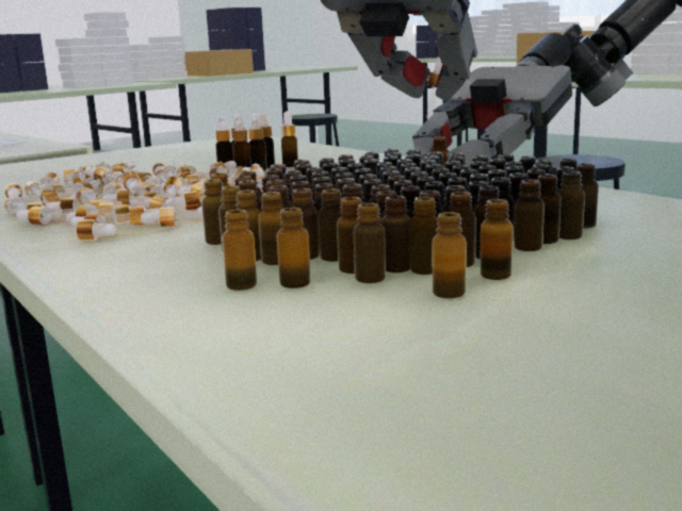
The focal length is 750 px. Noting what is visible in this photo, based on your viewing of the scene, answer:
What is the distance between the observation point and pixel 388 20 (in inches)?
28.51

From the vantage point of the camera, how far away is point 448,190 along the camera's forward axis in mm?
604

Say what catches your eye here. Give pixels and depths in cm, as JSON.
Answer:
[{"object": "amber bottle", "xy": [366, 245], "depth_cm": 55.2}]

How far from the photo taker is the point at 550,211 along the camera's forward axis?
0.637 meters

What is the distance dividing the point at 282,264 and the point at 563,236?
0.856ft

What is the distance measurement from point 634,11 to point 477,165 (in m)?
0.624

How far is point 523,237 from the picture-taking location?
2.045ft

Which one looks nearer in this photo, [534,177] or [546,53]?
[534,177]

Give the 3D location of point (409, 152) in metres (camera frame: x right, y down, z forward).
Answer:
(0.074, -0.110, 0.802)

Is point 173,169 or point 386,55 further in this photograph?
point 173,169

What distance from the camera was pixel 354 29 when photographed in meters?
0.795

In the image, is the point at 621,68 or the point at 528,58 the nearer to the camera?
the point at 528,58

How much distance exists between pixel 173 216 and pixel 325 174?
0.171 meters

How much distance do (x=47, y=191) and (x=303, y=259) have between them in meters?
0.462

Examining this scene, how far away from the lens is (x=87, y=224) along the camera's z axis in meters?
0.713

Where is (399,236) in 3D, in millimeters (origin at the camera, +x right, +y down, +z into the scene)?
(45, -14, 574)

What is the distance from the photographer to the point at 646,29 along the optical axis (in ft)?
3.817

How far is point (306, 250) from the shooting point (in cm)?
55.3
